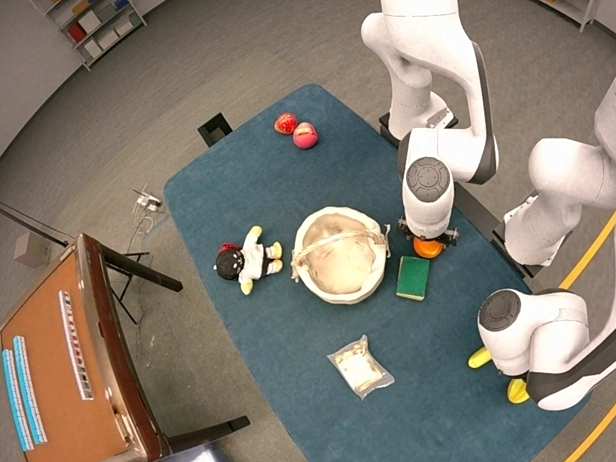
the depth at the bread bag at (367, 376) in cm? Just the number.
64.8
Work out how far the white lined basket at (351, 273) is from the pink peach at (302, 133). [cm] Just the number.
45.5
How far is the bread bag at (367, 376) from the surface at (366, 427) in cm? Just the number.
14.0
